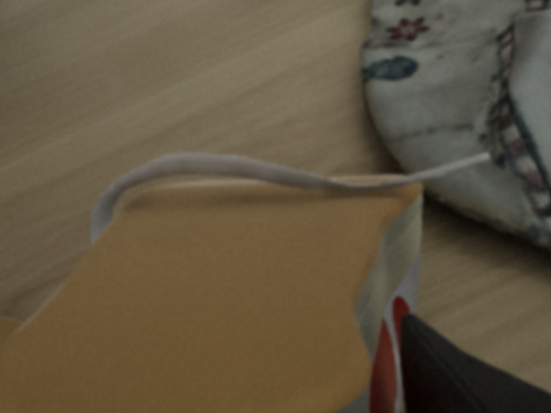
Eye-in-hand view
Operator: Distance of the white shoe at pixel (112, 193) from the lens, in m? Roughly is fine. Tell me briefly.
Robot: Approximately 0.26 meters.
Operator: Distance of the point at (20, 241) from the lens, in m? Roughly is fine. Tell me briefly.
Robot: Approximately 0.42 meters.
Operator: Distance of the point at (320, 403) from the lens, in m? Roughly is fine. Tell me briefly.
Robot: Approximately 0.12 meters.
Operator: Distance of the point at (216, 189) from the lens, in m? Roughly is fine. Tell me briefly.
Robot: Approximately 0.28 meters.
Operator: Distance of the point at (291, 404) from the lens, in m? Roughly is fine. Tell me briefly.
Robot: Approximately 0.12 meters.
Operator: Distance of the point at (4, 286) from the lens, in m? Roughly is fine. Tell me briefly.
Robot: Approximately 0.40 meters.
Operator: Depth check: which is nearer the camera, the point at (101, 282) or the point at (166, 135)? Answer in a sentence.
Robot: The closer one is the point at (101, 282).
